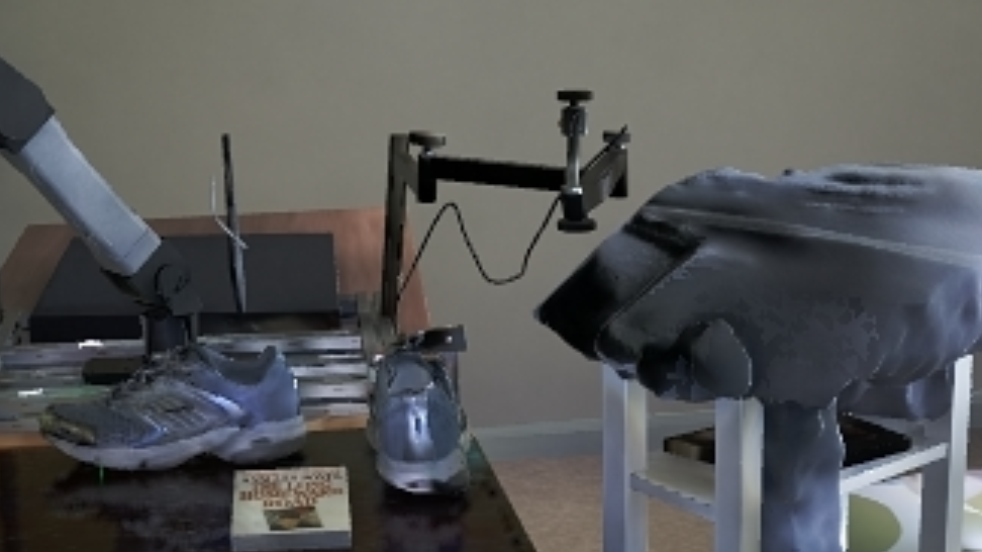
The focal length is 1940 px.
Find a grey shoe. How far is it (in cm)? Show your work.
Position in the image: (268, 404)
Endpoints: (42, 415), (300, 399)
Apparent span = √((300 − 42)² + (415 − 399)²) = 258 px
True span ≈ 25.8 cm
Depth = focal length × true span / apparent span = 1940 × 25.8 / 258 = 194.0 cm
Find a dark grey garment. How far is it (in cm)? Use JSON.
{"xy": [913, 265], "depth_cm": 164.1}
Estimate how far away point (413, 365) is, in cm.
188.9
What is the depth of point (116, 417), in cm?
193.0
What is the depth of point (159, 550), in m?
1.720
